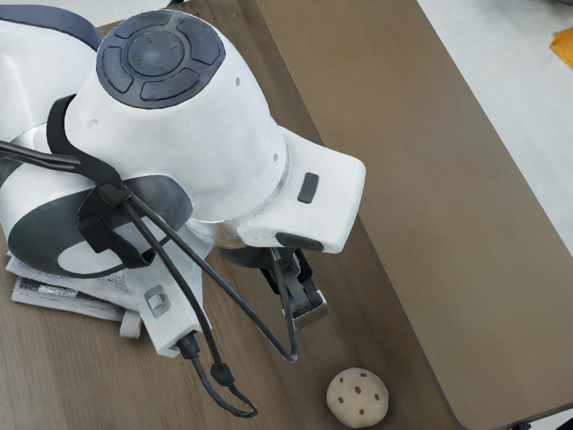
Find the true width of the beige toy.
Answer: 5.4 centimetres
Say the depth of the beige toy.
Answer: 87.0 centimetres
